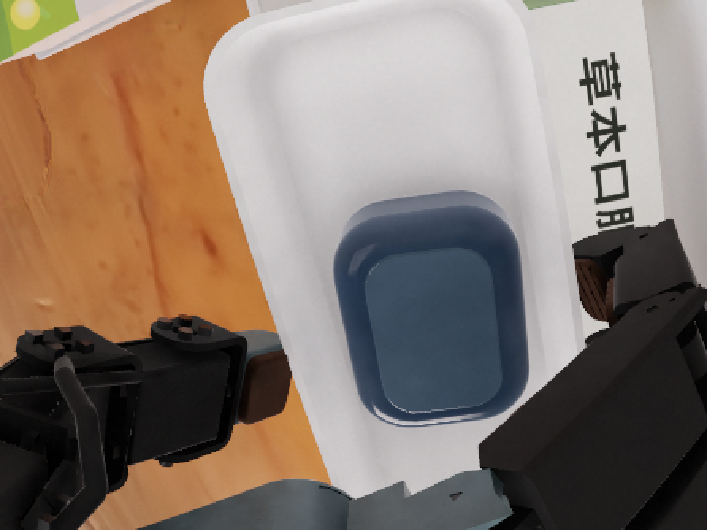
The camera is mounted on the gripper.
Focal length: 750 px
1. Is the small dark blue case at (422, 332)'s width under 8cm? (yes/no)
yes
